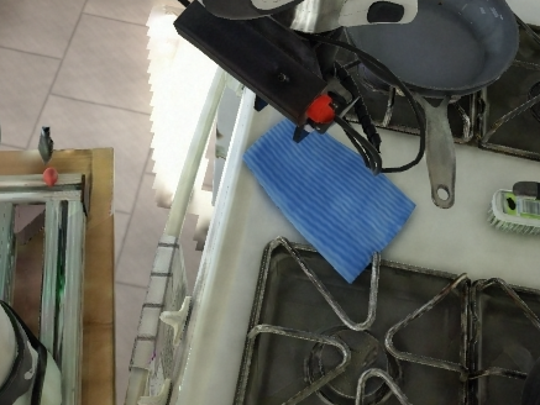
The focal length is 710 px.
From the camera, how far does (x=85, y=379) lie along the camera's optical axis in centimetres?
76.2

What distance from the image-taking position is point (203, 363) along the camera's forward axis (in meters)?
0.662

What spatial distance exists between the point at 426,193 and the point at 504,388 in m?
0.223

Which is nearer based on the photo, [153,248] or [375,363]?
[375,363]

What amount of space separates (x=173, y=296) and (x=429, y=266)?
12.96 inches

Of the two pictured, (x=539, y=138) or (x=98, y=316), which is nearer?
(x=98, y=316)

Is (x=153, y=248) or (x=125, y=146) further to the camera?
(x=125, y=146)

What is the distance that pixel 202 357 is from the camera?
2.180 feet

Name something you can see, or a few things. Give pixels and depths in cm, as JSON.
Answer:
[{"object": "blue fabric", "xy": [313, 185], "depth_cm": 77.6}, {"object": "burner grate", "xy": [375, 257], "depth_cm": 70.6}, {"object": "whitish bar", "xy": [205, 125], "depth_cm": 97.2}, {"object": "stove knob", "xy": [173, 321], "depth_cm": 73.6}]

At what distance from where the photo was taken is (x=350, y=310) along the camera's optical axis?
73.3cm

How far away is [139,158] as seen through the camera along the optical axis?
1840 mm

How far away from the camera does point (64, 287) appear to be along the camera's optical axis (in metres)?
0.770

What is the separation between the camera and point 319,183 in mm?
779

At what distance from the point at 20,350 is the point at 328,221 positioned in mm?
328

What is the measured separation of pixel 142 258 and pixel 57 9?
2.757 feet

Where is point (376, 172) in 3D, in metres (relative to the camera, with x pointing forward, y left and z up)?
(0.606, -0.091, 0.026)

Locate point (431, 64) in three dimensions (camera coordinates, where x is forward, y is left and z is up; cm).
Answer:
(83.1, -19.1, 16.3)

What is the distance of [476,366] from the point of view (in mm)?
697
